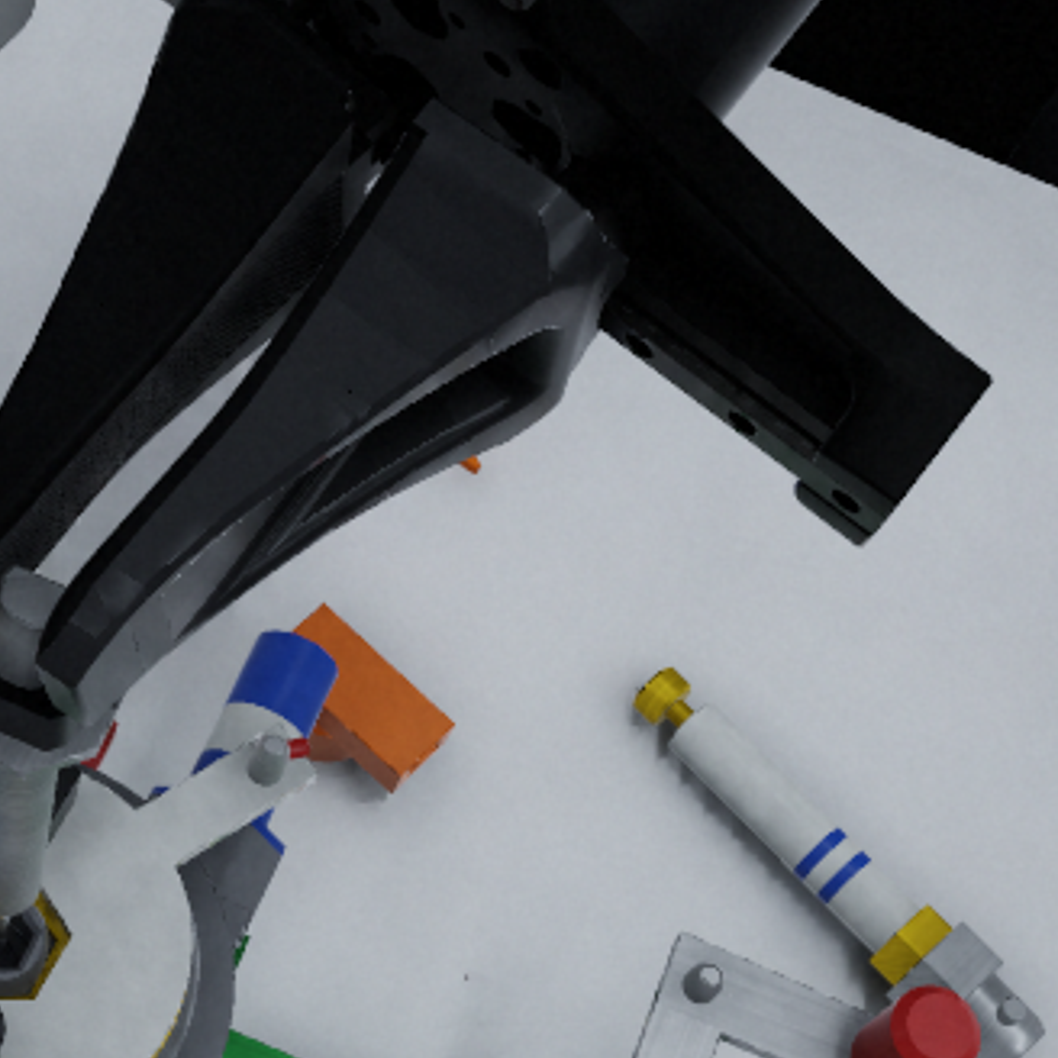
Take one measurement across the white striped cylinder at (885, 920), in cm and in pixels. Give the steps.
Actual size ≈ 10.9 cm
Edges: (648, 683), (1022, 1057)
Apparent size = √((1022 - 648)² + (1057 - 683)²) = 529 px
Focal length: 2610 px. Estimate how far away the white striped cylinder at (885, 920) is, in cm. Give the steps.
Depth = focal length × actual size / apparent size = 2610 × 10.9 / 529 = 53.8 cm
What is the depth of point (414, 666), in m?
0.559
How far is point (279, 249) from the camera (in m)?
0.294
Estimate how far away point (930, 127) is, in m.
1.110
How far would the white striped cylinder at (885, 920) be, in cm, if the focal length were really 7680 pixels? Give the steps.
Depth = focal length × actual size / apparent size = 7680 × 10.9 / 529 = 158.2 cm
